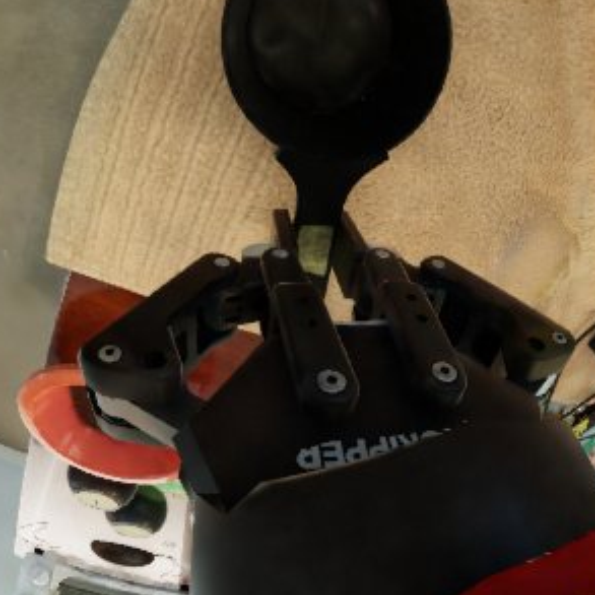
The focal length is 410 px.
Can you tell if the black mouse located at [139, 559] is closer to the camera than the small black pan located at [348, 21]?
=> Nope
Which of the surface at [41, 439] and the surface at [589, 189] is at the front, depth-wise?
=> The surface at [589, 189]
What depth does the camera see the surface at [490, 31] at?
=> Around 174 mm
The surface at [169, 374] and the surface at [96, 476]: which of them is farther from the lens?
=> The surface at [96, 476]
Please tell me the depth of the surface at [433, 269] as seen from the camera.
=> Around 127 mm
Tell me the distance between the camera and the surface at [189, 74].
=> Around 170 mm
